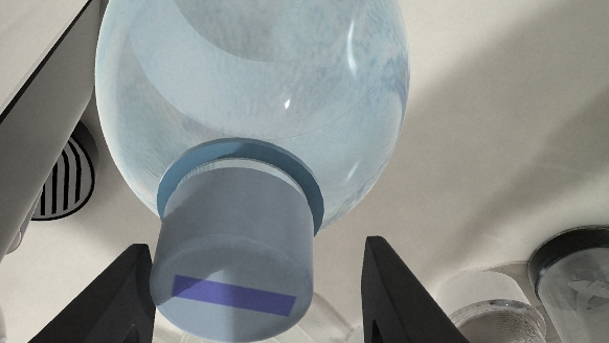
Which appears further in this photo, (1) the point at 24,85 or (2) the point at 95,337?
(1) the point at 24,85

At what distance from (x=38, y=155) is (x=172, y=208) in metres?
0.225

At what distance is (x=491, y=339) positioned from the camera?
1.475 feet

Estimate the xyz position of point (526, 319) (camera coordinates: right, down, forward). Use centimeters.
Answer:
(18.7, 12.4, 47.2)

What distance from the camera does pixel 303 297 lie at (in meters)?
0.093

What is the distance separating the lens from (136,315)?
9.7 centimetres

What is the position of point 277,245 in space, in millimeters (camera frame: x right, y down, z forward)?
(-4, 12, 87)

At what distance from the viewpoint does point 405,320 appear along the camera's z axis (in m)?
0.075

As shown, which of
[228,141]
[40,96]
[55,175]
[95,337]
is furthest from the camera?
[55,175]

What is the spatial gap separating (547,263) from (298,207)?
436 mm

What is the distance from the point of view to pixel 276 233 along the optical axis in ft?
0.291

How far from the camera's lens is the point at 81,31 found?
0.321 m

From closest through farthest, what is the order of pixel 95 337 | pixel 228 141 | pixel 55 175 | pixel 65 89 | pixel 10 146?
1. pixel 95 337
2. pixel 228 141
3. pixel 10 146
4. pixel 65 89
5. pixel 55 175

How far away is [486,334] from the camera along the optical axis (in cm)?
45.6

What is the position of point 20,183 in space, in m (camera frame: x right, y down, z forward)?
(-0.139, 0.006, 0.268)

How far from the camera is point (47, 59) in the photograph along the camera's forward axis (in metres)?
0.270

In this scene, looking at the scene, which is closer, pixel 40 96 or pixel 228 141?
pixel 228 141

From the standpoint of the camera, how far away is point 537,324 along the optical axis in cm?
48.8

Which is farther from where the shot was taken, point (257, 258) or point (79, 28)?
point (79, 28)

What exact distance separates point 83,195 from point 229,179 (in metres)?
0.361
